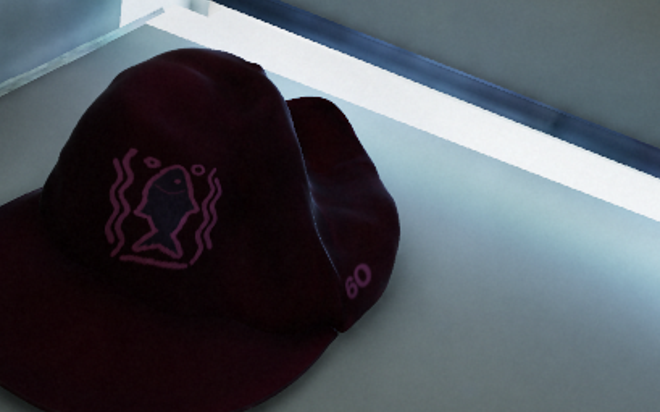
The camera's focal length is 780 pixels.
1. Report the depth value at the dark red cap @ (x=176, y=233).
0.392 metres
2. Determine whether pixel (x=21, y=374) or pixel (x=657, y=155) is closer to the camera.
Pixel (x=21, y=374)
3. Do you think pixel (x=254, y=155) or pixel (x=512, y=76) is closer to the camera?
Pixel (x=254, y=155)
4. How far away from the viewer does pixel (x=325, y=328) sit?
0.418 metres
